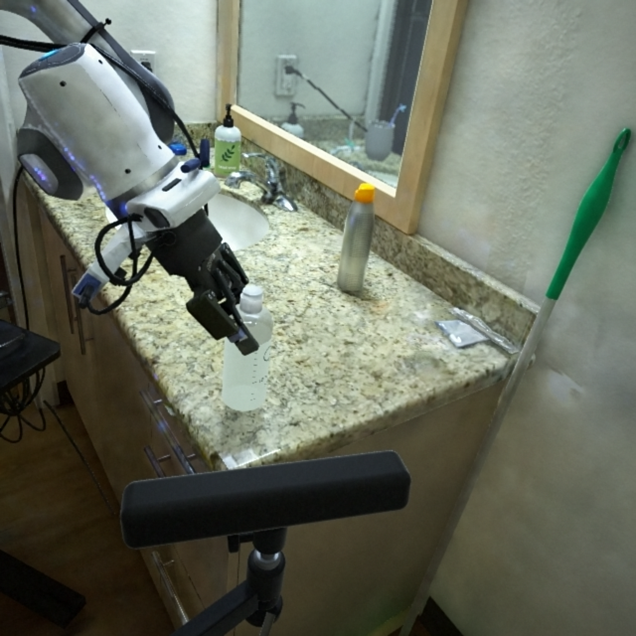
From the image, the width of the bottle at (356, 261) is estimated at 0.052 meters.
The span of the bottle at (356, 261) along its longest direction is 0.165 meters.
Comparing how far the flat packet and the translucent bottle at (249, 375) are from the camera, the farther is the flat packet.
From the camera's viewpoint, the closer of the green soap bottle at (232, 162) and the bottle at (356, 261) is the bottle.
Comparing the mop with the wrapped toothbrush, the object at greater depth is the wrapped toothbrush.
